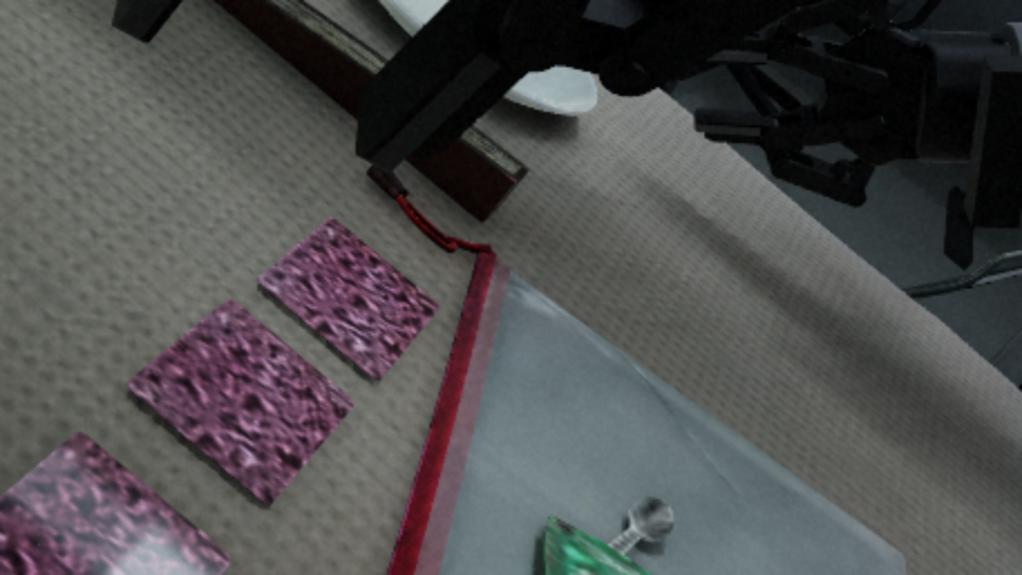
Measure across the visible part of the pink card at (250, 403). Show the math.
Real size: about 5.8 cm
Endpoints: (176, 340), (312, 455)
Apparent size = sqrt((312 - 176)^2 + (455 - 340)^2) = 178 px
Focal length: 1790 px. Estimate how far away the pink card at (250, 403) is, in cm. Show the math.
Depth = focal length * real size / apparent size = 1790 * 5.8 / 178 = 58.3 cm
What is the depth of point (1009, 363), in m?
1.707
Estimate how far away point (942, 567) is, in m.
0.858
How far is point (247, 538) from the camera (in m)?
0.531
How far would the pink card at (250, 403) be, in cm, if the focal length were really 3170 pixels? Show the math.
Depth = focal length * real size / apparent size = 3170 * 5.8 / 178 = 103.3 cm
